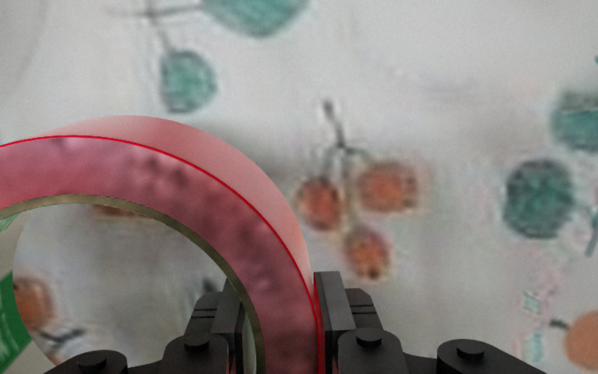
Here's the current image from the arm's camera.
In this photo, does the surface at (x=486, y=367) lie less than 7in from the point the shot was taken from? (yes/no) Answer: yes
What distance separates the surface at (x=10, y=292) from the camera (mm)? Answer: about 170mm
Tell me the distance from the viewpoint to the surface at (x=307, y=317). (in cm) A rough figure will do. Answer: about 13cm
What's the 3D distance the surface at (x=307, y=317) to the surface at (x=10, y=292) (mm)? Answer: about 96mm
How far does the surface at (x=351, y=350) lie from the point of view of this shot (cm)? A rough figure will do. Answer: about 11cm
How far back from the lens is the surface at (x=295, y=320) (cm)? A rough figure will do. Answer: about 13cm
